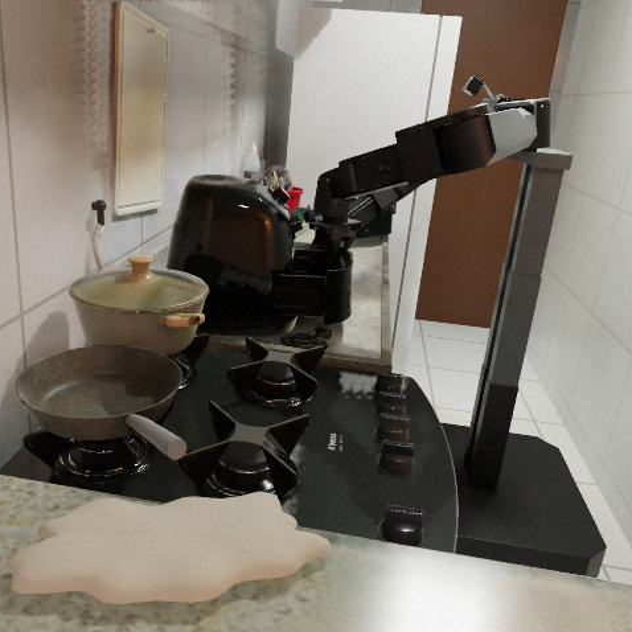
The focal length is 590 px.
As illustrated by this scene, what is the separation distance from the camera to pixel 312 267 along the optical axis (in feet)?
4.465

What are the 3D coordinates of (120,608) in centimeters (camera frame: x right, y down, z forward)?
(-13.2, 19.8, 40.4)

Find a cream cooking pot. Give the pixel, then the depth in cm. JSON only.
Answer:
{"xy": [103, 327], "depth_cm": 86.3}

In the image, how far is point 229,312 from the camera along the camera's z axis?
113.5 centimetres

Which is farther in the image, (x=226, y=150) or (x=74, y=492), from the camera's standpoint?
(x=226, y=150)

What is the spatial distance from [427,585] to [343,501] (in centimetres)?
28.6

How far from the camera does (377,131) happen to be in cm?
230.7

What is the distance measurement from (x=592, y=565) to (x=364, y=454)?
1.151m

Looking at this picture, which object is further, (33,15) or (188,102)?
(188,102)

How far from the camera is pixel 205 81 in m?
1.581

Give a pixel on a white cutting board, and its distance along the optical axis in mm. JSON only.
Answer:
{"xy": [147, 52], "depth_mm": 1153}

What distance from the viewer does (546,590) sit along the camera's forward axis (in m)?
0.464

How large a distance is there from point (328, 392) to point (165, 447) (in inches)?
17.76

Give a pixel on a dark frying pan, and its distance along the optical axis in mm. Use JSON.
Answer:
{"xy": [142, 381], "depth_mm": 827}

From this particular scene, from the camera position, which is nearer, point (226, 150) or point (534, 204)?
point (534, 204)

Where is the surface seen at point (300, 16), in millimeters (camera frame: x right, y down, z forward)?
(-58, -1125, 2195)

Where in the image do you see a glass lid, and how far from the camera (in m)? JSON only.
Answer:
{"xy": [131, 286], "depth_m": 0.891}

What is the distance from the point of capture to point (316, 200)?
1.284 metres

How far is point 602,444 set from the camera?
2.373m

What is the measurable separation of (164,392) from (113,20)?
67.5 cm

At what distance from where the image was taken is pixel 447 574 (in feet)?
1.535
